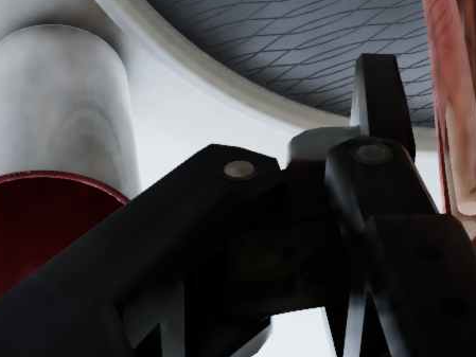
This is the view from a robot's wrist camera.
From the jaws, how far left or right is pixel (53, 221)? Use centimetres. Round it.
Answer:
15 centimetres left
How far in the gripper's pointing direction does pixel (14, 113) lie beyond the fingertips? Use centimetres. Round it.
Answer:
about 18 centimetres
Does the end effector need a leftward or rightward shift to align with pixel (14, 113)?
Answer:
left
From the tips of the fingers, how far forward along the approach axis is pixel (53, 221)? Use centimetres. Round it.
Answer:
about 21 centimetres
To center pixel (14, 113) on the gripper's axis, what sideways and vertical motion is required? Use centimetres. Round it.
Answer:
15 centimetres left / 9 centimetres down
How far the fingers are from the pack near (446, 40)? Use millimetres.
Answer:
about 16 millimetres
